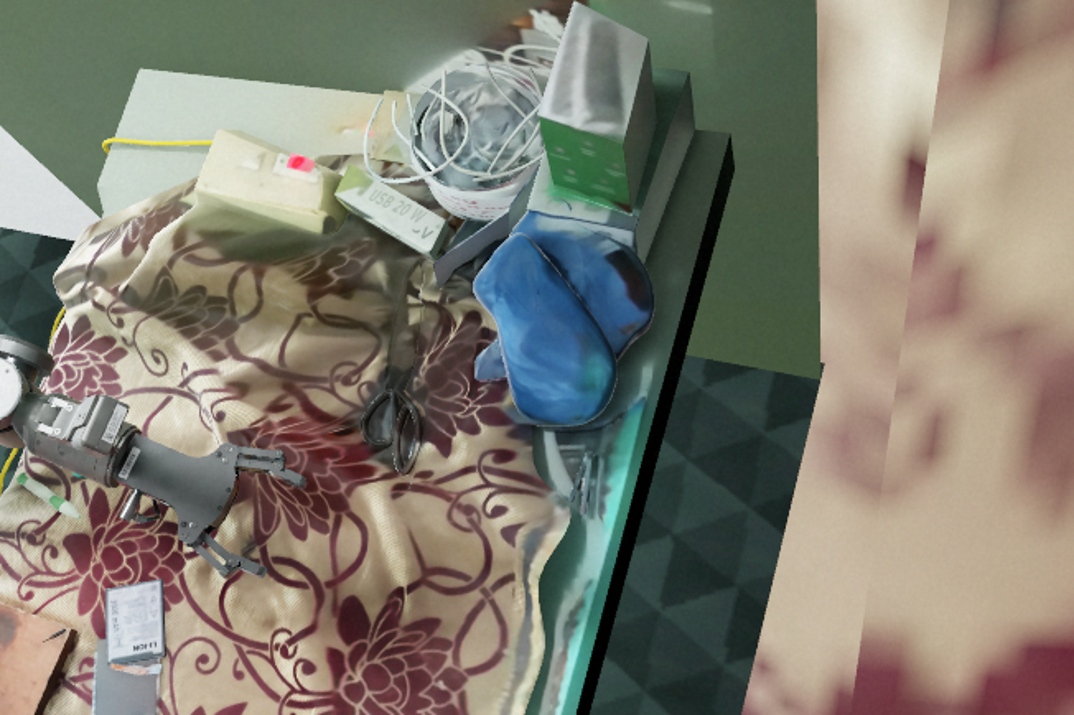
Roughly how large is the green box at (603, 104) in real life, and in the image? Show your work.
True span ≈ 15.9 cm
Opposite edges: (574, 195), (628, 28)
Apparent span = √((628 - 574)² + (195 - 28)²) = 176 px
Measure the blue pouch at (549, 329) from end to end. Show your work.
True span ≈ 16.6 cm
Opposite edges: (509, 386), (614, 240)
Apparent span = √((614 - 509)² + (386 - 240)²) = 180 px
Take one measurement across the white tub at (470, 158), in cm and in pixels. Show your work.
True span ≈ 14.2 cm
Opposite edges: (454, 71), (454, 213)
Apparent span = 213 - 71 = 142 px
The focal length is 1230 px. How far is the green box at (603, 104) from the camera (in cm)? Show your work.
Depth = focal length · true span / apparent span = 1230 · 15.9 / 176 = 111.1 cm
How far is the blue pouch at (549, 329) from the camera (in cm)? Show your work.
Depth = focal length · true span / apparent span = 1230 · 16.6 / 180 = 113.4 cm
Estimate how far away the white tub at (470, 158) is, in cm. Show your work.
Depth = focal length · true span / apparent span = 1230 · 14.2 / 142 = 123.0 cm
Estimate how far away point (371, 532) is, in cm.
117.3
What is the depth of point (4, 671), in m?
1.23
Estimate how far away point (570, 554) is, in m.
1.12
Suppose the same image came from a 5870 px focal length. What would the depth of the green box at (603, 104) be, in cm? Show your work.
Depth = focal length · true span / apparent span = 5870 · 15.9 / 176 = 530.3 cm
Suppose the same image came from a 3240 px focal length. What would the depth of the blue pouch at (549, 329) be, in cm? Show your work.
Depth = focal length · true span / apparent span = 3240 · 16.6 / 180 = 298.8 cm
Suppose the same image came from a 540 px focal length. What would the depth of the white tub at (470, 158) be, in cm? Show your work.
Depth = focal length · true span / apparent span = 540 · 14.2 / 142 = 54.0 cm
